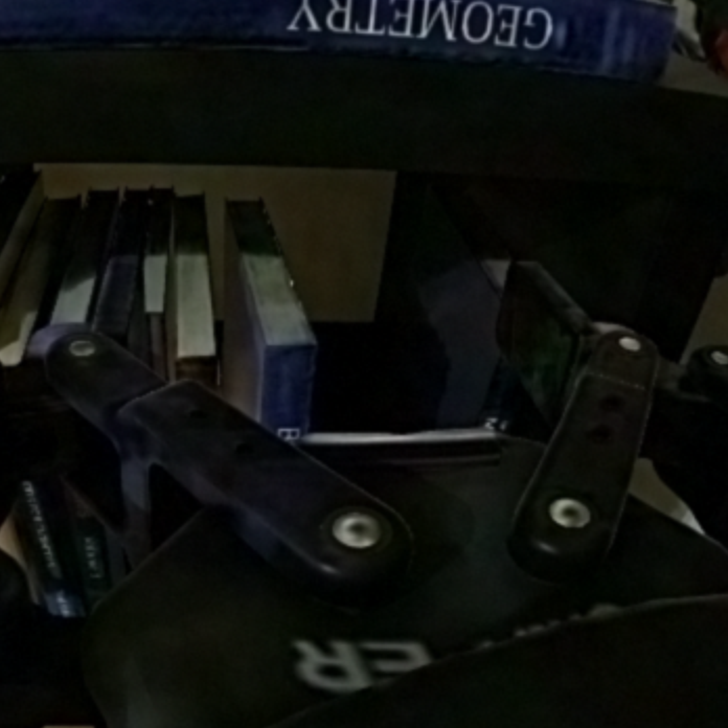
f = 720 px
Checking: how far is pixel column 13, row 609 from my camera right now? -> 6.5 centimetres
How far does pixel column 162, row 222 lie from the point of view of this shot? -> 39.8 centimetres
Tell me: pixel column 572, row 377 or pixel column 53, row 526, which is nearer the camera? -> Pixel column 572, row 377
